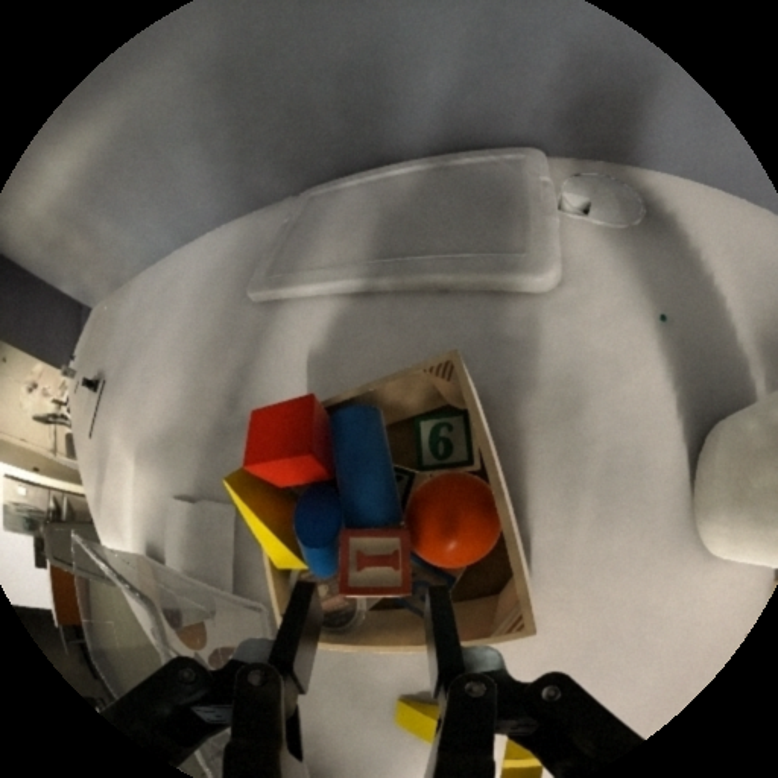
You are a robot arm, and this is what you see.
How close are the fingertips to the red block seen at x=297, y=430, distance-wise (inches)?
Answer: Roughly 3.1 inches.
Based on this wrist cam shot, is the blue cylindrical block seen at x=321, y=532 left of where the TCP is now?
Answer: yes
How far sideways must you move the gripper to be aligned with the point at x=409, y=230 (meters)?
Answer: It's 0.024 meters to the right.
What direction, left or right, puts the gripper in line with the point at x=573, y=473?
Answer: Right, I think.
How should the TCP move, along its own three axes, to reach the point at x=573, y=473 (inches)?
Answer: Move 4.4 inches to the right, 0.7 inches up and 2.3 inches forward.
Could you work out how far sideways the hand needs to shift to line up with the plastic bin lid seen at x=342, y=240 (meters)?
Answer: That's 0.042 meters to the left.
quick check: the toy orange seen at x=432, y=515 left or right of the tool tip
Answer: The answer is right.
